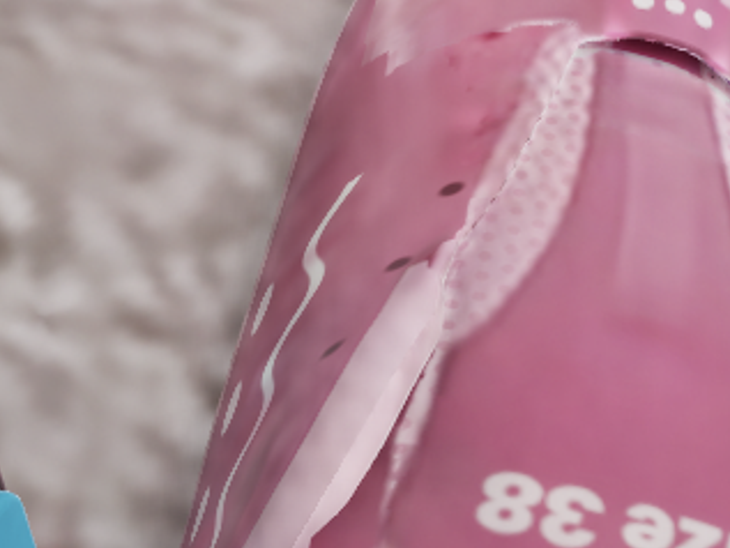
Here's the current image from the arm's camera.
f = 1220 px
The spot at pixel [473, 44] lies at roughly 20.4 centimeters from the camera.
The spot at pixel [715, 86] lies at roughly 20.1 centimeters from the camera.
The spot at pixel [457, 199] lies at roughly 17.4 centimeters from the camera.
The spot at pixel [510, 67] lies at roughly 19.5 centimeters from the camera.
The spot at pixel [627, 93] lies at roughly 19.3 centimeters from the camera.
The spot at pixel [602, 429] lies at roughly 14.6 centimeters from the camera.
